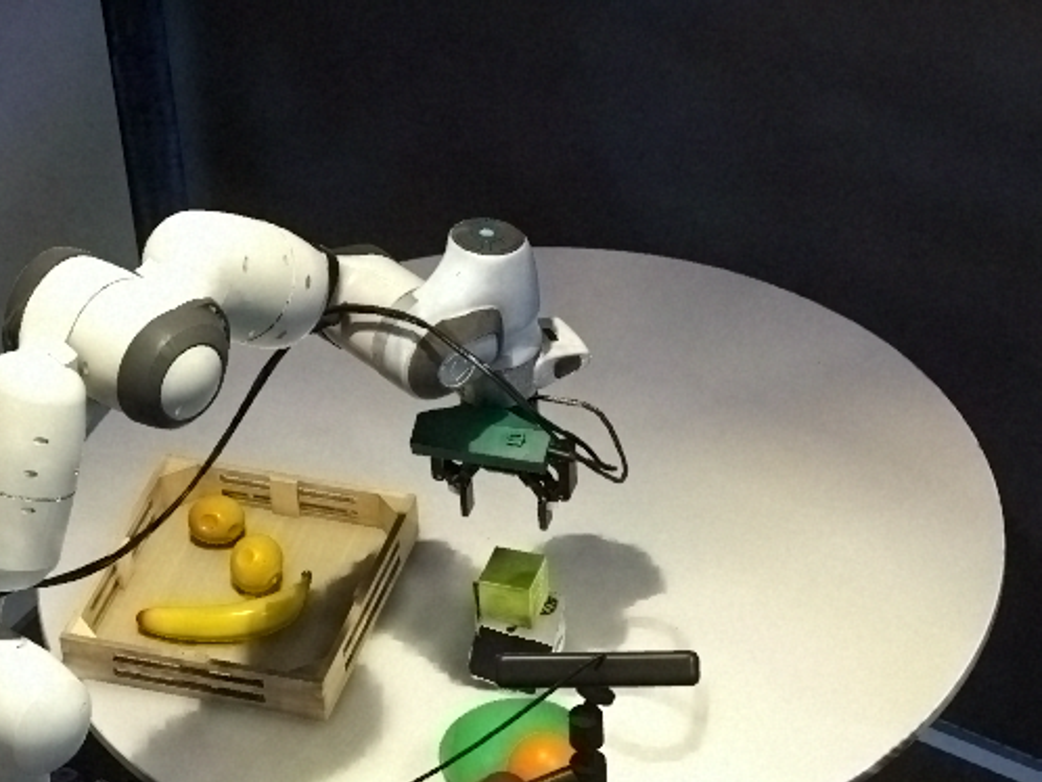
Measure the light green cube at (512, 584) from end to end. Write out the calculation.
Actual size ≈ 7.4 cm
Opposite edges: (505, 622), (520, 549)
Size in pixels = √((520 - 505)² + (622 - 549)²) = 75 px
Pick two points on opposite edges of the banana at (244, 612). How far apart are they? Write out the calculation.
Actual size ≈ 15.5 cm
Opposite edges: (156, 633), (305, 598)
Size in pixels = √((305 - 156)² + (633 - 598)²) = 153 px
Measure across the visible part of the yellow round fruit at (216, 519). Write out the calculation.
Actual size ≈ 5.9 cm
Opposite edges: (188, 519), (244, 519)
Size in pixels = 244 - 188 = 56 px
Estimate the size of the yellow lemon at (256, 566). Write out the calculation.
Actual size ≈ 6.0 cm
Opposite edges: (256, 533), (256, 591)
Size in pixels = 591 - 533 = 58 px
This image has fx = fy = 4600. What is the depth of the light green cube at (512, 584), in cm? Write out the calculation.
Distance = focal length × actual size / size in pixels = 4600 × 7.4 / 75 = 453.9 cm
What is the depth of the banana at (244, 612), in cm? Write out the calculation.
Distance = focal length × actual size / size in pixels = 4600 × 15.5 / 153 = 466.0 cm
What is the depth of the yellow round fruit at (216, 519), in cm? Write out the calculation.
Distance = focal length × actual size / size in pixels = 4600 × 5.9 / 56 = 484.6 cm
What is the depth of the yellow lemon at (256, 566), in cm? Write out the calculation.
Distance = focal length × actual size / size in pixels = 4600 × 6.0 / 58 = 475.9 cm
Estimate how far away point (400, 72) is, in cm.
544.9
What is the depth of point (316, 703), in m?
4.568
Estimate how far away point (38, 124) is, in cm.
550.3
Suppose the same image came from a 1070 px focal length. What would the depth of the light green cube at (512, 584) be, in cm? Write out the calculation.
Distance = focal length × actual size / size in pixels = 1070 × 7.4 / 75 = 105.6 cm
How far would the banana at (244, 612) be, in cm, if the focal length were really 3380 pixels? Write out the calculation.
Distance = focal length × actual size / size in pixels = 3380 × 15.5 / 153 = 342.4 cm
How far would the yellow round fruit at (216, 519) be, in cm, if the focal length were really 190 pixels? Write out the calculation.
Distance = focal length × actual size / size in pixels = 190 × 5.9 / 56 = 20.0 cm
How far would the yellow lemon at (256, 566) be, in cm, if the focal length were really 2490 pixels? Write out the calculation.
Distance = focal length × actual size / size in pixels = 2490 × 6.0 / 58 = 257.6 cm
